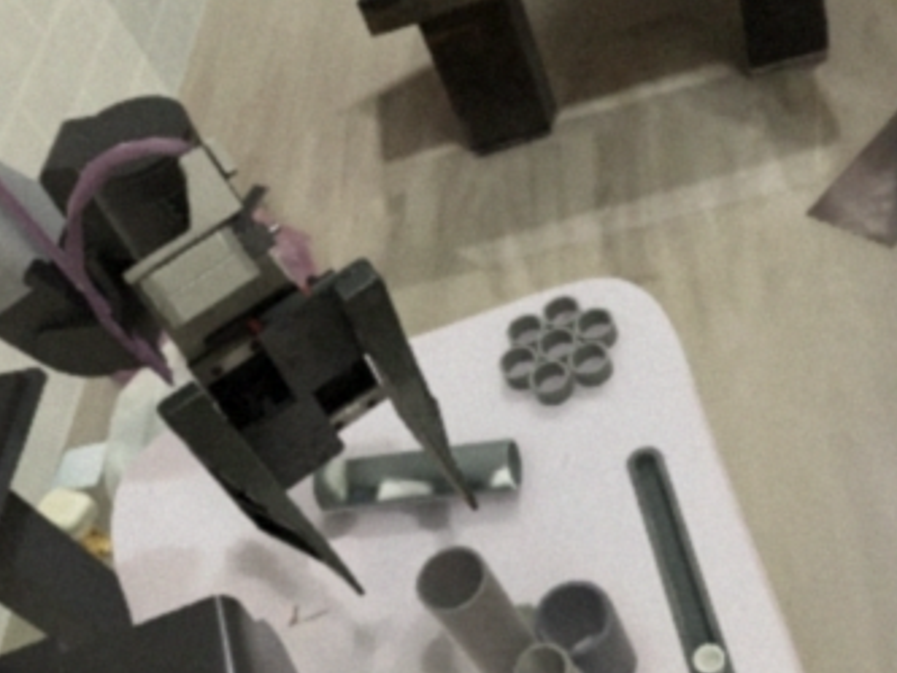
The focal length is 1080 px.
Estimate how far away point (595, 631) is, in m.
0.580
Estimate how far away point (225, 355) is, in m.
0.483
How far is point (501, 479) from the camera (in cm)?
63.0
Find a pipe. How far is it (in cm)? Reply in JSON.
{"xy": [487, 644], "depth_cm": 48.2}
